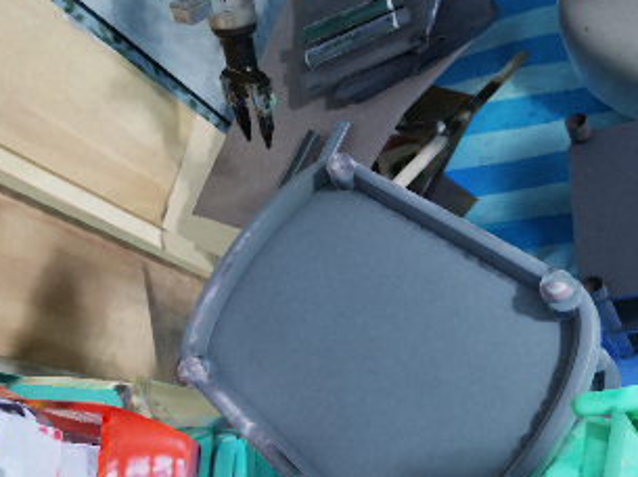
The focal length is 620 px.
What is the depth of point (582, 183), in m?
0.92
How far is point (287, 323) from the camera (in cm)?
70.1
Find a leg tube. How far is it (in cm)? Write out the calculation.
Position in the image: (392, 21)
Edge pixels: (306, 60), (409, 13)
Size in pixels = sqrt((409 - 306)^2 + (60 - 13)^2) = 113 px
Real size ≈ 20.3 cm
Distance = focal length * real size / size in pixels = 620 * 20.3 / 113 = 111.4 cm
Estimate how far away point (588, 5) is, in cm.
113.9
